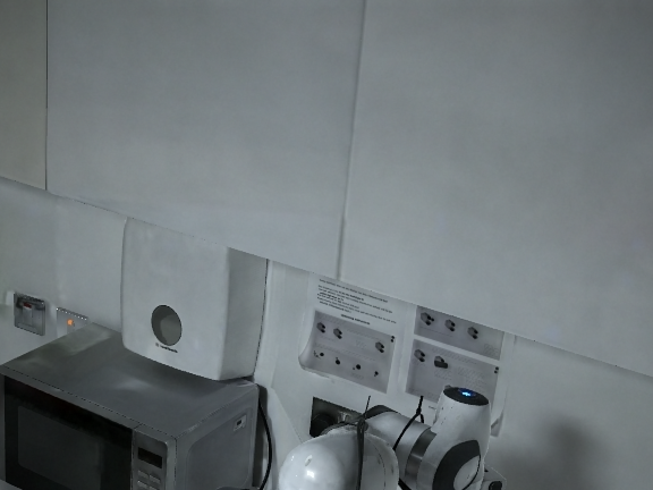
Please give distance of pixel (336, 356) from pixel (505, 369). I need it in metres. Leave out the unit.
0.34
How far into the scene is pixel (503, 227), counting from the camera? I need it in metres. Leave out the unit.
1.70
Give the depth of pixel (618, 326) relative to the camera. I need it in metres. Leave out the unit.
1.65
What's the distance to pixel (30, 160) from the camera position? I need it in metres. Leave out the unit.
2.13
Distance between pixel (423, 360) and pixel (503, 227) please
I need it in metres. Leave out the unit.
0.53
